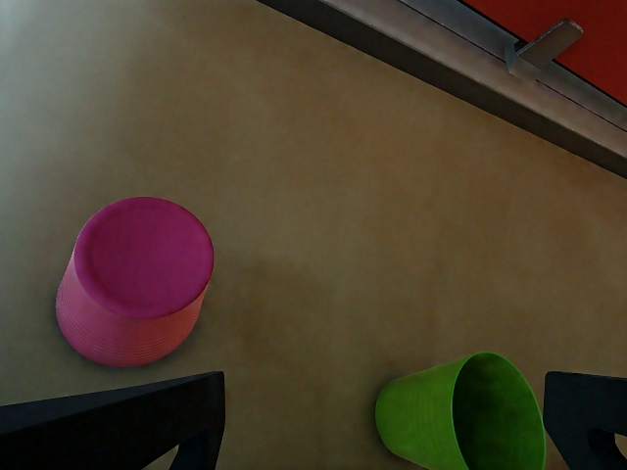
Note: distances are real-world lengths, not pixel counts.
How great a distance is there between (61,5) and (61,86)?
0.07 meters

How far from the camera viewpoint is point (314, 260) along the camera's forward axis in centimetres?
28.8

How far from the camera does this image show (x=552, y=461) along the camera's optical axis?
1.080ft

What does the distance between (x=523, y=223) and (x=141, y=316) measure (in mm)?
451

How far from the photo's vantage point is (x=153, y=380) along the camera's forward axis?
207 millimetres

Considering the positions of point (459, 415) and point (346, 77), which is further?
point (346, 77)

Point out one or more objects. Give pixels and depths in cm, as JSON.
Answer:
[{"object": "pink plastic cup", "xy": [139, 246], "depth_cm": 14.9}]

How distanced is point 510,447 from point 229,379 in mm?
180

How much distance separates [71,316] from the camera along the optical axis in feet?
0.55

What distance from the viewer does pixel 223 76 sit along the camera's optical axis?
1.023 ft

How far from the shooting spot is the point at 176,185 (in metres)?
0.26

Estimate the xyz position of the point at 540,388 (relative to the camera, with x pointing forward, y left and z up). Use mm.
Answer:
(357, -219, -148)

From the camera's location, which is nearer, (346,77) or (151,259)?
(151,259)

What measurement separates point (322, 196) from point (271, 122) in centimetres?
7.7

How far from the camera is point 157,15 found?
0.992 feet

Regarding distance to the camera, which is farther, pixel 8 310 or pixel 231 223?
pixel 231 223

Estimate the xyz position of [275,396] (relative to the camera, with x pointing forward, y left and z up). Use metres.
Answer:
(0.236, 0.024, -0.103)

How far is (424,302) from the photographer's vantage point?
0.33 meters
